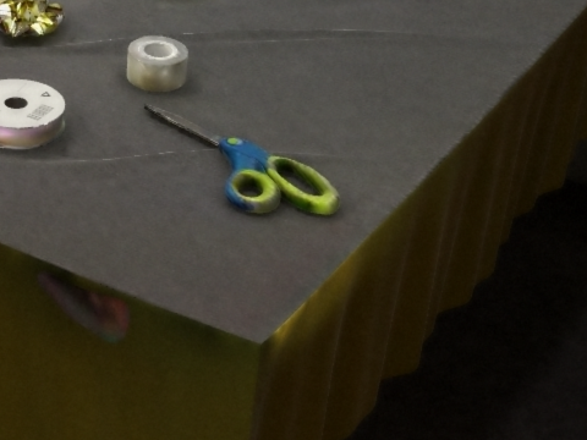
Q1. How far is the white ribbon spool at (22, 109) from where the picture was taken?
(A) 1.74 m (B) 0.98 m
A1. (A)

Q2. Depth of the point at (125, 185) from the viewer?
(A) 5.55 m (B) 3.07 m (C) 1.70 m
A2. (C)

Q3. Of the two, the point at (77, 257) and the point at (456, 439), which one is farther back?
(A) the point at (456, 439) (B) the point at (77, 257)
A3. (A)

